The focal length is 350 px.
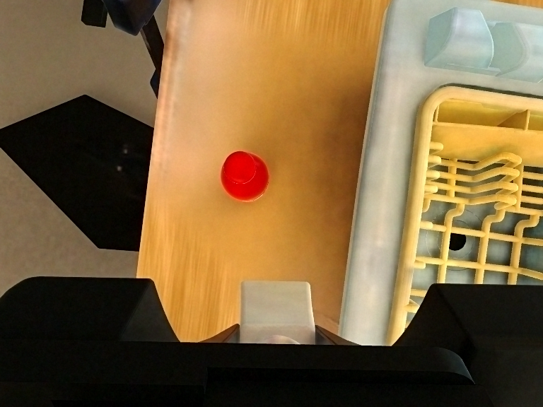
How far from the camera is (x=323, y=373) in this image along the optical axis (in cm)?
3.6

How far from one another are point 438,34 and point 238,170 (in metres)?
0.143

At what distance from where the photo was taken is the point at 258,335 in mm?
135

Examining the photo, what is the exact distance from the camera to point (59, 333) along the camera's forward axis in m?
0.040

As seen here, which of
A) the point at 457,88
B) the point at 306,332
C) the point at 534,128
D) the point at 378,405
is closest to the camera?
the point at 378,405

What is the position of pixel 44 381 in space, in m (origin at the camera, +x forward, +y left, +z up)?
(0.034, 0.022, -0.018)

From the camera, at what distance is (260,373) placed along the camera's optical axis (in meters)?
0.036

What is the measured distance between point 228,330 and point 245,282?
5.4 cm

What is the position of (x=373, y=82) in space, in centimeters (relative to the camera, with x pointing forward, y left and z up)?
(22.1, -6.5, 7.8)

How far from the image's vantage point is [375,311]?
0.689ft

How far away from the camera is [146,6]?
25.6cm

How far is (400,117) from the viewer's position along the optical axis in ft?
0.693

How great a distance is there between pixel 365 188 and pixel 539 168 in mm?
156

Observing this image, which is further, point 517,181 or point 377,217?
point 517,181

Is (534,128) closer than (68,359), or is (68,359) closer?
(68,359)

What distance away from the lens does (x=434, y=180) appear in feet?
0.869

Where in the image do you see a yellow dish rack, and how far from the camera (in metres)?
[459,116], 0.227 metres
